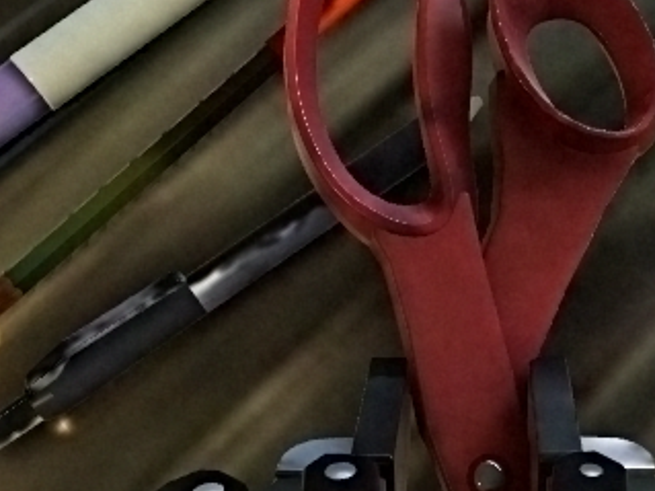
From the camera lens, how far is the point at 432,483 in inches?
10.73

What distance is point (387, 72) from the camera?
0.303 metres

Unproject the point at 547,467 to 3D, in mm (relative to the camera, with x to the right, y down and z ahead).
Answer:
(35, 35, 183)

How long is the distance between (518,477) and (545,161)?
0.060m

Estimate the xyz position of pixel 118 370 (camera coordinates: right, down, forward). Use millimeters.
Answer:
(-47, 28, 278)

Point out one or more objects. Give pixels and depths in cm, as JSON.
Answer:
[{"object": "black pen", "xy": [290, 231], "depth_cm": 28.2}, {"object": "red scissors", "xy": [467, 405], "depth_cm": 20.9}, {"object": "dark pencil", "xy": [239, 89], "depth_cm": 29.7}]

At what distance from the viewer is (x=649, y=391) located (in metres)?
0.274

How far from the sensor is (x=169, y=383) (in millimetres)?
284

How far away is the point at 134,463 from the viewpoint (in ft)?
0.916

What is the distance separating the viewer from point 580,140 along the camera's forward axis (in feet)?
0.721

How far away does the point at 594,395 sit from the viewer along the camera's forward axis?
274 mm

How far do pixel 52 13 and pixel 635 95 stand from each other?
0.161 m

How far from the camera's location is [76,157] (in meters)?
0.302
